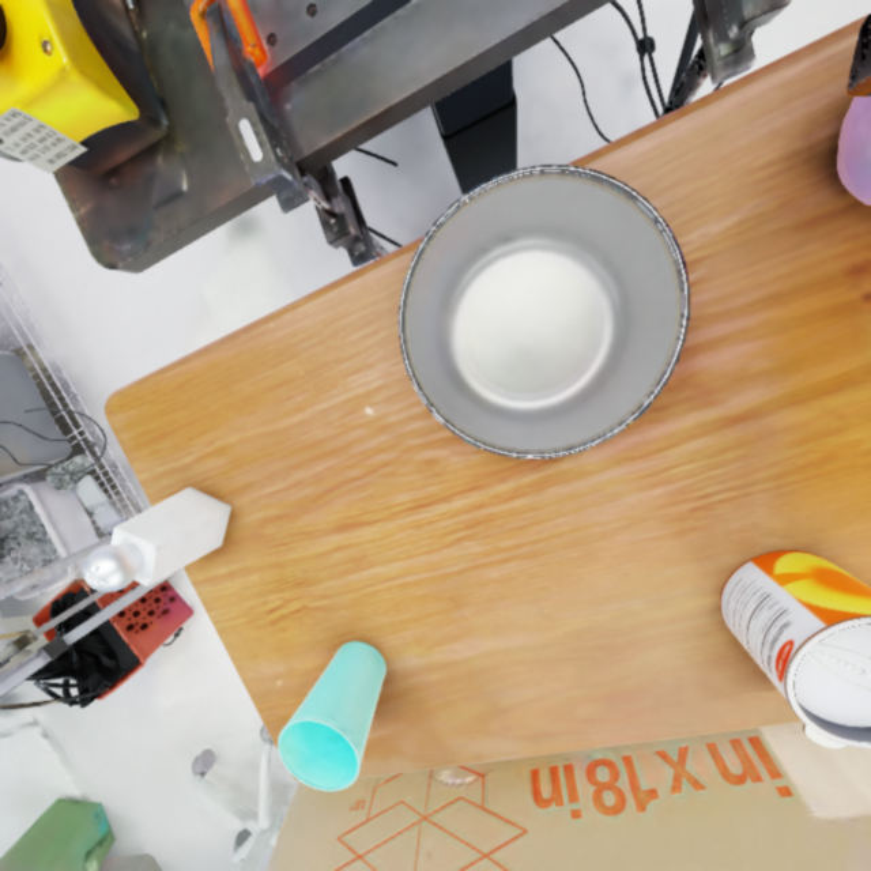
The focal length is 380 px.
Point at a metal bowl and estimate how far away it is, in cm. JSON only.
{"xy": [527, 321], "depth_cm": 20.6}
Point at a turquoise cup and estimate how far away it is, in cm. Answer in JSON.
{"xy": [350, 701], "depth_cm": 22.5}
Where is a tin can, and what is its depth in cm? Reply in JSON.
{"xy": [761, 595], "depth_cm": 19.3}
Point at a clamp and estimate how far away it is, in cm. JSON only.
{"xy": [256, 121], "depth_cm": 17.9}
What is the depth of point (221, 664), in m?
1.339
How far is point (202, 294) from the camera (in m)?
1.058
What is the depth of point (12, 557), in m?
1.095
